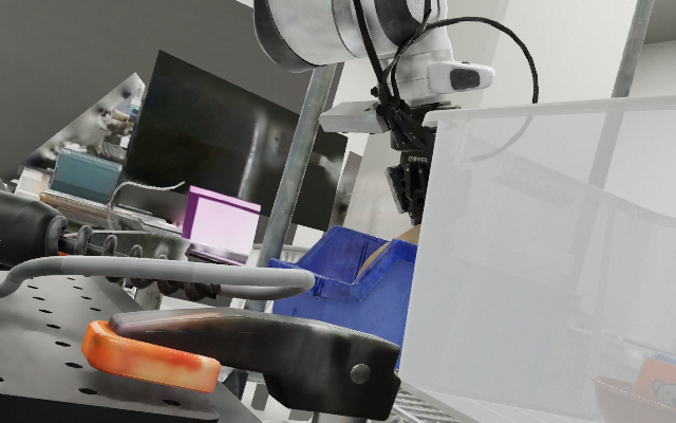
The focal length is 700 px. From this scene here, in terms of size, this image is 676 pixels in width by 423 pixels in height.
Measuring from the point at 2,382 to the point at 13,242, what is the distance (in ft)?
0.23

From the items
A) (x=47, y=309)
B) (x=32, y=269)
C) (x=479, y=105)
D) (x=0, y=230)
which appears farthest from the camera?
(x=479, y=105)

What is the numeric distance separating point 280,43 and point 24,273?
1.811ft

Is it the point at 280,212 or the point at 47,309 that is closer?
the point at 47,309

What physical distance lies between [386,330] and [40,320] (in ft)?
1.65

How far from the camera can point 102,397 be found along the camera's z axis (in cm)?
19.9

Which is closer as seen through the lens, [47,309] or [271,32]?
[47,309]

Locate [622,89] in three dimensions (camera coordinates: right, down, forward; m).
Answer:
(0.443, -0.190, 1.086)

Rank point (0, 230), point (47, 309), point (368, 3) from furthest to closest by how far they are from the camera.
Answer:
point (368, 3) → point (47, 309) → point (0, 230)

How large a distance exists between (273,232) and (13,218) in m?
0.58

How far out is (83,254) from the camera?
0.815 ft

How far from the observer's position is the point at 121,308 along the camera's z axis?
41.9cm

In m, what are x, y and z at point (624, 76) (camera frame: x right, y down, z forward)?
(0.447, -0.210, 1.088)

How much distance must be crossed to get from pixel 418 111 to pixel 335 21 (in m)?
0.15

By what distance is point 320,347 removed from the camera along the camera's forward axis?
0.771 feet

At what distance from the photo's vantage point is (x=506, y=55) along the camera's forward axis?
262.8 cm

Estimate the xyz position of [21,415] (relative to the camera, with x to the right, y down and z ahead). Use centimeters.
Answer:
(-8.2, 5.3, 18.1)

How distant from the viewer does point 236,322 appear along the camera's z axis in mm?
218

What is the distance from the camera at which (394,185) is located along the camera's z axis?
2.813ft

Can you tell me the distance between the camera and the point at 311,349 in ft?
0.76

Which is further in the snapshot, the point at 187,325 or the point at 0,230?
the point at 0,230

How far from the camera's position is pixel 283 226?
0.83 meters

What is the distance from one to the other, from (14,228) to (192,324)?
0.264 feet
